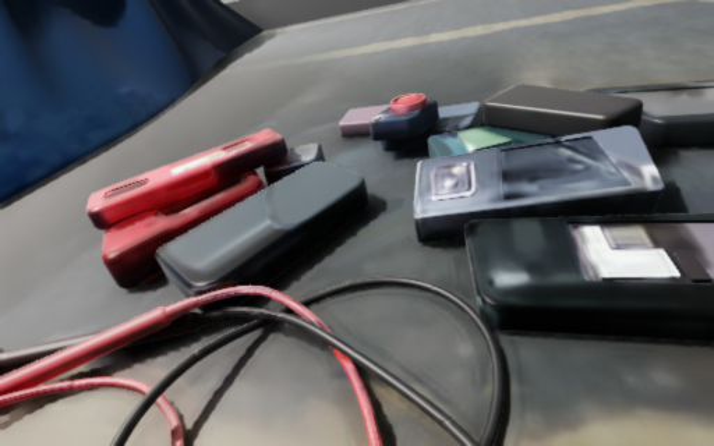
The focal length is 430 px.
Q1. Which is more close to camera, the spot at pixel (491, 326) or the narrow red phone at (222, 160)? Answer in a sentence.
A1. The spot at pixel (491, 326) and the narrow red phone at (222, 160) differ in depth, and the closer of them is the spot at pixel (491, 326).

Q2. How far is it from the narrow red phone at (222, 160) over to the spot at pixel (195, 395)? Roughly is fine. Answer in a sentence.
A2. A straight line from the narrow red phone at (222, 160) to the spot at pixel (195, 395) would be 15cm long.

Q3. how far away is the dark phone at (568, 117) from the camera in this shot
Roughly is fine. Answer in a sentence.
A3. Looking through the camera, the dark phone at (568, 117) is about 22cm away.

Q4. I want to know how far the spot at pixel (117, 195) is from the camera. Roughly is fine. Answer in a sentence.
A4. The distance from the camera to the spot at pixel (117, 195) is 24cm.

Q5. Which is at a greater distance from the camera, the spot at pixel (635, 152) or the spot at pixel (34, 441)? Answer in a sentence.
A5. Between the spot at pixel (635, 152) and the spot at pixel (34, 441), the more distant from the lens is the spot at pixel (635, 152).

Q6. Checking: how far is the spot at pixel (102, 312) from my camera right now? Roughly is fine. Answer in a sentence.
A6. The spot at pixel (102, 312) appears at a camera distance of 21cm.

Q7. Determine whether the spot at pixel (377, 390) is positioned at a distance of less than 7.5cm from the camera. Yes or no?
A7. No

